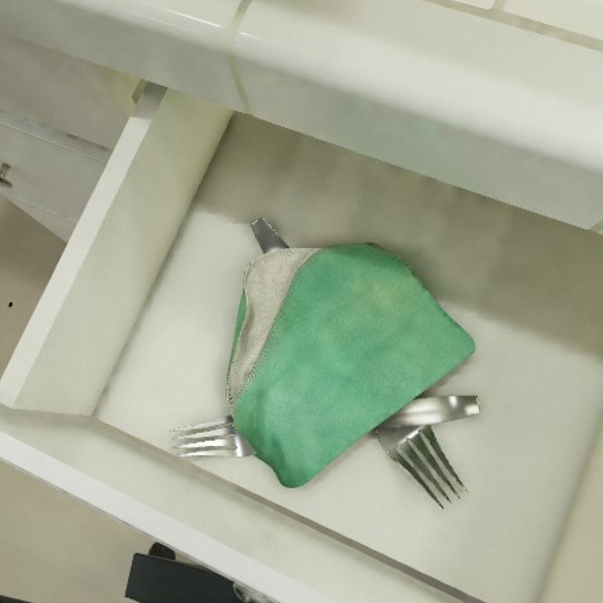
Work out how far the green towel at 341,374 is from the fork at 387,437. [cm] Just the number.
5
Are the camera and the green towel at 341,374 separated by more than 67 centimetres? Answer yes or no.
no
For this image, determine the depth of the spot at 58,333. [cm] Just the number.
30
